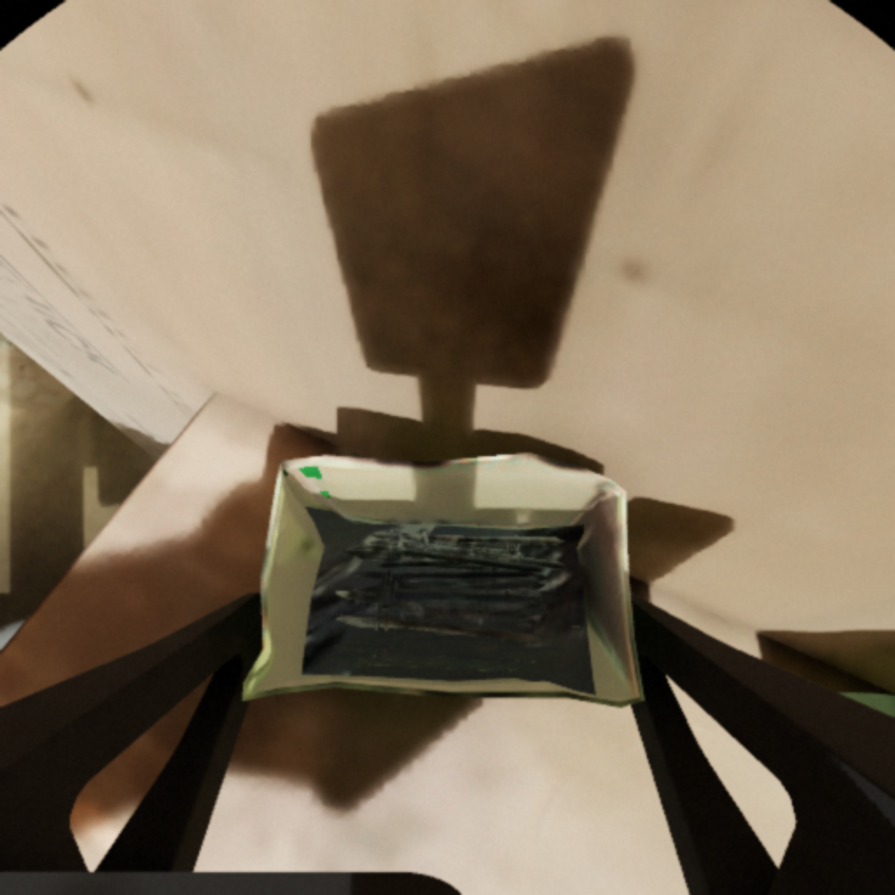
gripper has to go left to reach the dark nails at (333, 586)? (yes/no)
Yes
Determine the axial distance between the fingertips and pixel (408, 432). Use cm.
Approximately 4.7 centimetres
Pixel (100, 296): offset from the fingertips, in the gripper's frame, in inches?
Left: 4.9 inches, up: 2.8 inches and forward: 3.3 inches
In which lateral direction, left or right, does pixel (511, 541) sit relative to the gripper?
Right
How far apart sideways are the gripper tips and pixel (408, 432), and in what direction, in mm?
Left: 11 millimetres
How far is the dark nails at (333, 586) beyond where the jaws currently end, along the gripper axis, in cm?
Approximately 0.8 centimetres
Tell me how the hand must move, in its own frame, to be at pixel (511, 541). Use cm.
Right: 1.9 centimetres, up: 1.4 centimetres and forward: 1.2 centimetres
